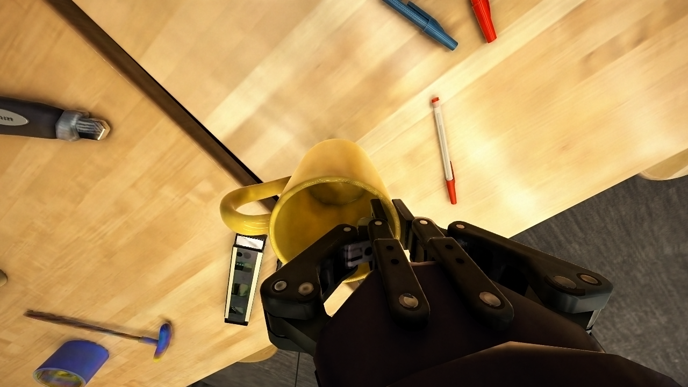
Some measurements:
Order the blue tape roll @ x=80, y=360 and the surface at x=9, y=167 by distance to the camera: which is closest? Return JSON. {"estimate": "surface at x=9, y=167"}
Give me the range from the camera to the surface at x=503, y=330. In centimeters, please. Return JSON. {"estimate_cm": 6.2}
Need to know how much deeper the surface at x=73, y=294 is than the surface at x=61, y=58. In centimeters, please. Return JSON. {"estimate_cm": 15.7}
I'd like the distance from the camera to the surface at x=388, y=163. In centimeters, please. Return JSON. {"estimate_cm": 28.1}
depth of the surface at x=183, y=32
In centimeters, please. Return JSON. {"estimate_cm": 21.2}
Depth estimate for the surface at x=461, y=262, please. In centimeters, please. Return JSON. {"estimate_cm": 8.2}
